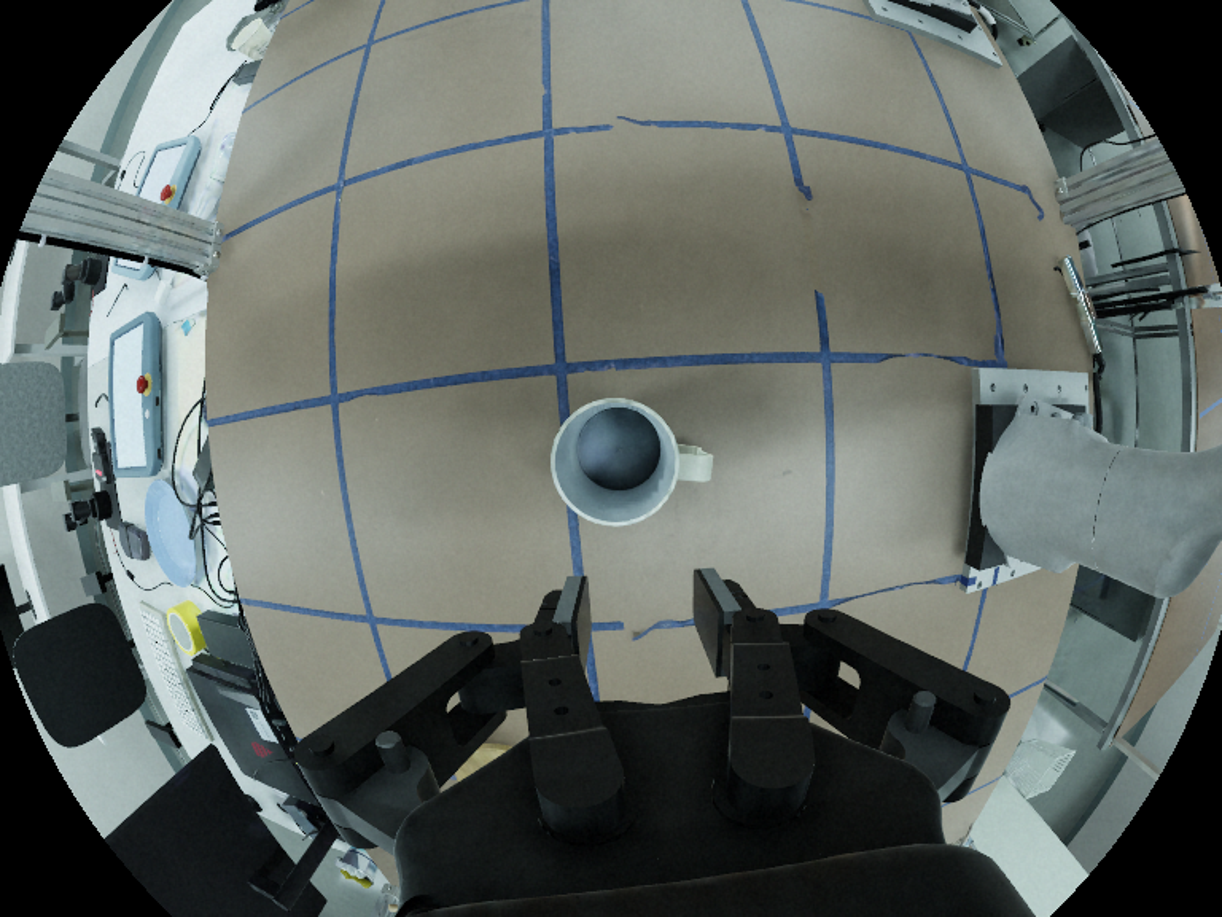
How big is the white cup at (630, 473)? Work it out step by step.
True size ≈ 8.3 cm
Edges: (565, 423), (666, 501)
Apparent size = √((666 - 565)² + (501 - 423)²) = 128 px
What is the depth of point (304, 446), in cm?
39.0
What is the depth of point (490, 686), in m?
0.10
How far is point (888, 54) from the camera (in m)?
0.30
